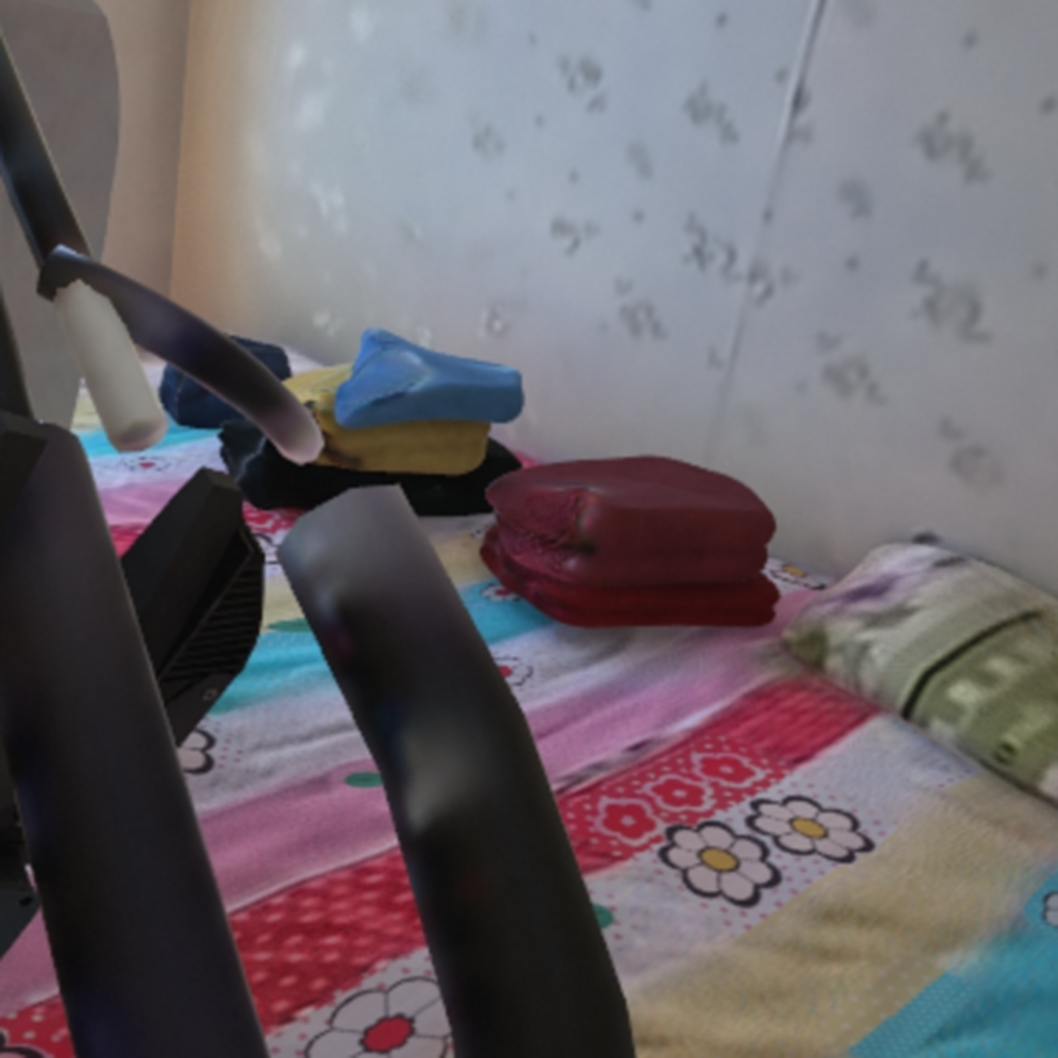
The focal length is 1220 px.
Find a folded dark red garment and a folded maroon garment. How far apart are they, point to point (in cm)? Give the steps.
Folded dark red garment: at (650, 543), depth ≈ 120.0 cm
Folded maroon garment: at (616, 607), depth ≈ 121.0 cm
Offset in the image plane ≈ 7.2 cm
Depth offset = 121.0 - 120.0 = 1.0 cm
Distance = √(offset in the image plane² + depth offset²) = √(7.2² + 1.0²) = 7.3 cm
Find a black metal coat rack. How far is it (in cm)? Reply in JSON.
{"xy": [63, 641], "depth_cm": 24.9}
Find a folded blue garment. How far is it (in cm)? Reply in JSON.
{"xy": [404, 390], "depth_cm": 133.4}
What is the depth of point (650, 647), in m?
1.240
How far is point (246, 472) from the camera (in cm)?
142.4
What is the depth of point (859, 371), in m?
1.347
